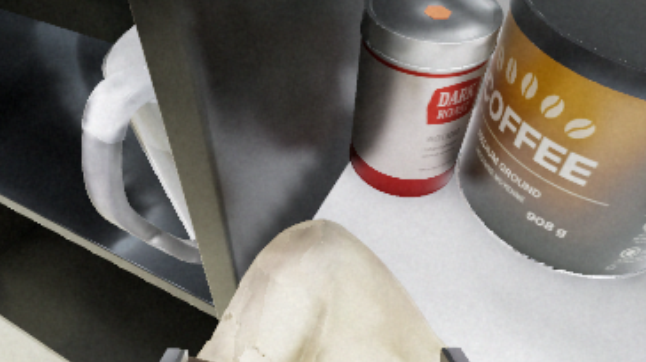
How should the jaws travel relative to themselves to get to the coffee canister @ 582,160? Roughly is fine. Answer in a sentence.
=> Travel 6 inches right, 3 inches up and 4 inches forward.
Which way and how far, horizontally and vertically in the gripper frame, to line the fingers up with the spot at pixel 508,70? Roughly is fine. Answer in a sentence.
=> The in-plane displacement from the gripper axis to the spot at pixel 508,70 amounts to 5 inches right and 5 inches up.
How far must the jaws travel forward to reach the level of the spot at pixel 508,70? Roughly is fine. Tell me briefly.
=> 5 inches along the approach axis.
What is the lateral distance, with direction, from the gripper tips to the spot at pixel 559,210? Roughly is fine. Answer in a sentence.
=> That's 6 inches right.
